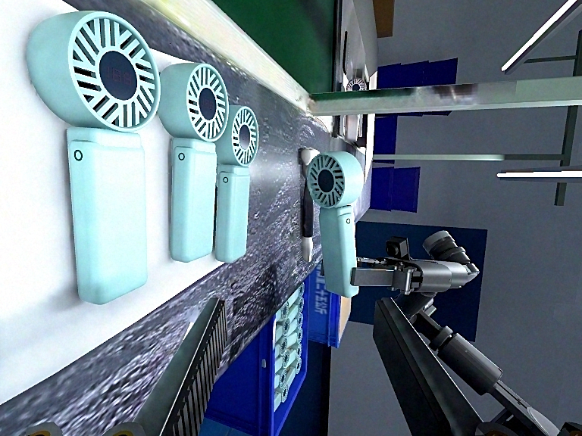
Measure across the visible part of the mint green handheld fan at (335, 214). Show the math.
Actual size ≈ 17.4 cm
Edge pixels: (335, 151), (335, 293)
Apparent size = 293 − 151 = 142 px
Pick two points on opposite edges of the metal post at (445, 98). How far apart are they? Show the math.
Actual size ≈ 5.3 cm
Edge pixels: (444, 84), (446, 110)
Apparent size = √((446 − 444)² + (110 − 84)²) = 26 px
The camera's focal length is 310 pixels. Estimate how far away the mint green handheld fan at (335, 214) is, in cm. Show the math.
Depth = focal length × actual size ÷ apparent size = 310 × 17.4 ÷ 142 = 38.0 cm
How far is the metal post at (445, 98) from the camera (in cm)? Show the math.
Depth = focal length × actual size ÷ apparent size = 310 × 5.3 ÷ 26 = 63.2 cm
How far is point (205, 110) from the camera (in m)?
0.271
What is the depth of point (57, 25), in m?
0.158
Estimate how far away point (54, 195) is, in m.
0.185
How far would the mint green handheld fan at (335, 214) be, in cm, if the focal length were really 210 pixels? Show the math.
Depth = focal length × actual size ÷ apparent size = 210 × 17.4 ÷ 142 = 25.7 cm
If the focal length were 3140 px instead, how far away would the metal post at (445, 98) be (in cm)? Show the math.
Depth = focal length × actual size ÷ apparent size = 3140 × 5.3 ÷ 26 = 640.1 cm
